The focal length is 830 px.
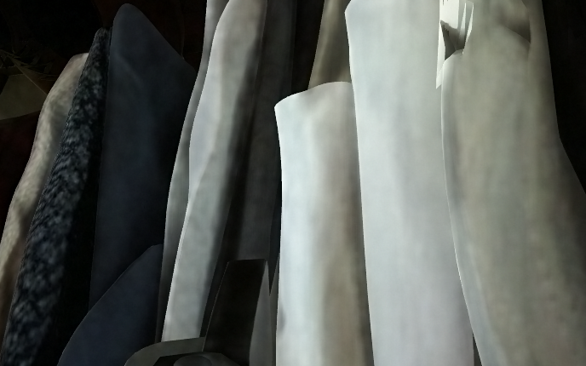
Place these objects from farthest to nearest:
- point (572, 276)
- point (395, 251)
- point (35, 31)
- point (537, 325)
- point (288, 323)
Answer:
point (35, 31)
point (288, 323)
point (395, 251)
point (572, 276)
point (537, 325)

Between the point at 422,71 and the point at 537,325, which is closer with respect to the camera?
the point at 537,325

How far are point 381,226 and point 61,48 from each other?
57.9cm

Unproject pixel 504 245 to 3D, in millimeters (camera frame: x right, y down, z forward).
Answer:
(62, 19, 240)

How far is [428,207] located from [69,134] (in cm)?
22.7

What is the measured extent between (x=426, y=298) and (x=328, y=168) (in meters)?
0.089

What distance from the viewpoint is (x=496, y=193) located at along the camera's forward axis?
0.817 feet

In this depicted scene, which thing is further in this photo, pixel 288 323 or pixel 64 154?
pixel 64 154

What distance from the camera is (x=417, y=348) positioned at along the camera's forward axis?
0.321 m

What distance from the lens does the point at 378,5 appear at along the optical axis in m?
0.407

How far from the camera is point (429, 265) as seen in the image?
0.336 metres

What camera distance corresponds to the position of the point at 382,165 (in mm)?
365

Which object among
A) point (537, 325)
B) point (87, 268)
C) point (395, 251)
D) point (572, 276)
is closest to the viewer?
point (537, 325)

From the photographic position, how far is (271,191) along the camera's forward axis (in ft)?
1.493

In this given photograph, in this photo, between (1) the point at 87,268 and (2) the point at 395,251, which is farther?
(1) the point at 87,268

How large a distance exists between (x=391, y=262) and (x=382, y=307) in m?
0.019

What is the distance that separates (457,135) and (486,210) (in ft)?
0.088

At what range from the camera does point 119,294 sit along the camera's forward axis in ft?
1.334

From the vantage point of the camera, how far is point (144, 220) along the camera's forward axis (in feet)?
1.488

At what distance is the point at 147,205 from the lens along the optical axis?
1.518ft

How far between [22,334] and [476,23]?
9.49 inches

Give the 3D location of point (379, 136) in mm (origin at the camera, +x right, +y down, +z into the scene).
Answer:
(39, -21, 372)

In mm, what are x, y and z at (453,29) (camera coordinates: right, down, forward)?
(59, -57, 303)
